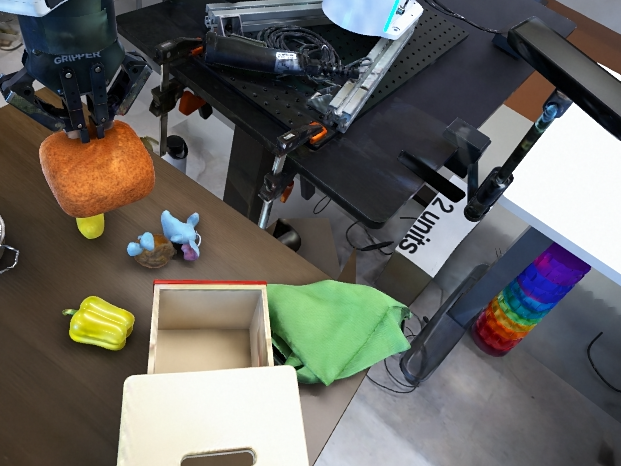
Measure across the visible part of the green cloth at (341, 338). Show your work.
Physical span: about 11.9 cm
Edges: (337, 281), (344, 377)
Span in pixels = sqrt((344 - 337)^2 + (377 - 281)^2) = 96 px
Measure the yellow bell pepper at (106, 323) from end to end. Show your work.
Physical span: about 7.4 cm
Edges: (63, 313), (132, 329)
Span in pixels = sqrt((132 - 63)^2 + (329 - 313)^2) = 71 px
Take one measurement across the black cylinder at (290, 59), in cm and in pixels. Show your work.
Physical span: about 26.0 cm
Edges: (203, 46), (359, 70)
Span in pixels = sqrt((359 - 203)^2 + (70 - 46)^2) = 158 px
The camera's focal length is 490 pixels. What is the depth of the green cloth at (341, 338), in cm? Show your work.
Distance = focal length * physical span / span in pixels = 490 * 11.9 / 96 = 60.7 cm
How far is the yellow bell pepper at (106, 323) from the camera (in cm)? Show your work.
Distance = focal length * physical span / span in pixels = 490 * 7.4 / 71 = 51.1 cm
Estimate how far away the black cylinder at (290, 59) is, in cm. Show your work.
Distance = focal length * physical span / span in pixels = 490 * 26.0 / 158 = 80.6 cm
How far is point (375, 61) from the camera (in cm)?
90.4
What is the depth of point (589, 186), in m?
0.872
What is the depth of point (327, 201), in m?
1.682
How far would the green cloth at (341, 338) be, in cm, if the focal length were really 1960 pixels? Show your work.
Distance = focal length * physical span / span in pixels = 1960 * 11.9 / 96 = 243.0 cm
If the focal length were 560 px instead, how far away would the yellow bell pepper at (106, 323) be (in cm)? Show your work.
Distance = focal length * physical span / span in pixels = 560 * 7.4 / 71 = 58.4 cm
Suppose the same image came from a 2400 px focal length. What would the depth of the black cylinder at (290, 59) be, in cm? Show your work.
Distance = focal length * physical span / span in pixels = 2400 * 26.0 / 158 = 394.9 cm
